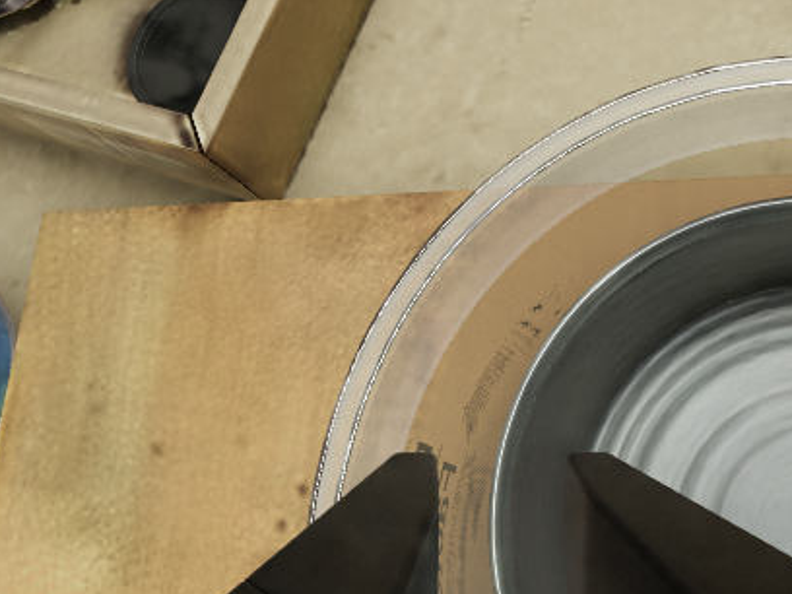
the spot at <103, 536> depth estimate (centimetres): 22
the spot at <103, 536> offset left or right of the fingertips (centimetres; use signs: + is left): +7
up/down move to align with the spot at <103, 536> (tool frame) (centimetres; positive means up): -6
